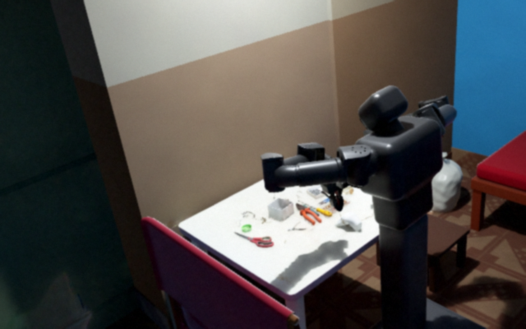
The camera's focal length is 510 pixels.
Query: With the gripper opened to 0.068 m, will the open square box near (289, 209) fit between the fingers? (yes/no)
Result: no
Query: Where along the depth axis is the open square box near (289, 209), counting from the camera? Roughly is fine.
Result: approximately 2.5 m
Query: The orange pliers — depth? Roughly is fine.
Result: approximately 2.5 m
